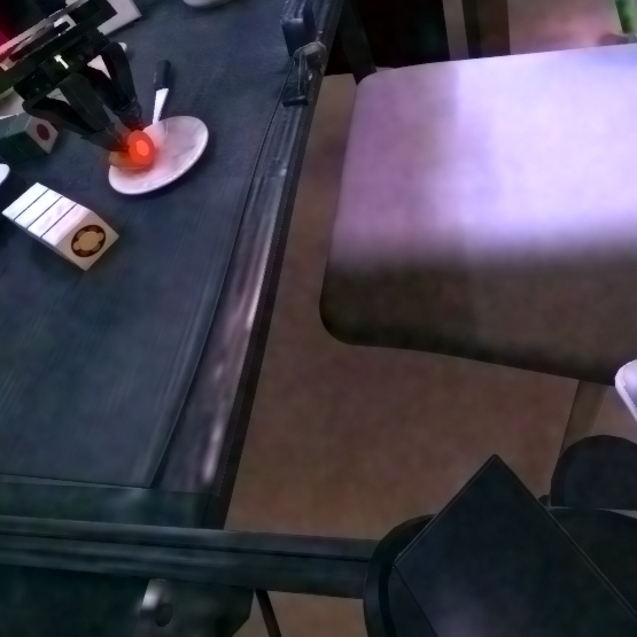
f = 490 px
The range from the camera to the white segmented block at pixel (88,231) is 414 millimetres.
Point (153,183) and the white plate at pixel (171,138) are 64 millimetres apart.
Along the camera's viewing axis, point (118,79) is 414 millimetres out.
